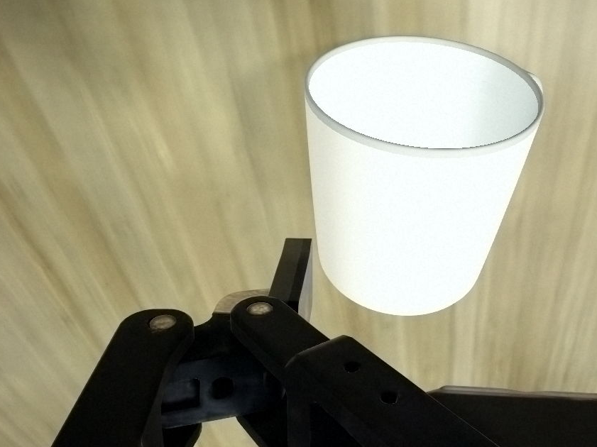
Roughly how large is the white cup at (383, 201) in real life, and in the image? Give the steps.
Physical size ≈ 9.8 cm
Endpoints: (347, 297), (445, 39)
Apparent size = √((445 - 347)² + (297 - 39)²) = 276 px
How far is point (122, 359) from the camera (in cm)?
9.7
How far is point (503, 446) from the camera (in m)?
0.083
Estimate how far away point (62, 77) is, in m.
0.194
